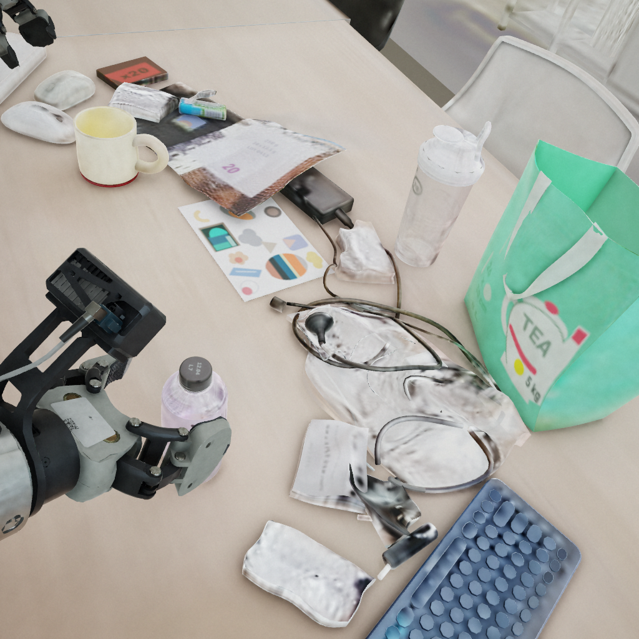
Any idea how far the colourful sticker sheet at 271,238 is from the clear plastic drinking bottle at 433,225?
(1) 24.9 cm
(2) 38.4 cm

1

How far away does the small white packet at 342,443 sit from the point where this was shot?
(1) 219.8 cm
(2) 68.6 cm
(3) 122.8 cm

2

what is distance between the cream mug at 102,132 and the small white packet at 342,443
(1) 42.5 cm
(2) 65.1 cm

2

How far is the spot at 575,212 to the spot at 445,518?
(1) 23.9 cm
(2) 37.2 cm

2

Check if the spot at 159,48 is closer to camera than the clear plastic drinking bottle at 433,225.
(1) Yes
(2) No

2

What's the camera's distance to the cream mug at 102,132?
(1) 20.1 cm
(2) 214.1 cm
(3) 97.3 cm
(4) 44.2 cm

3

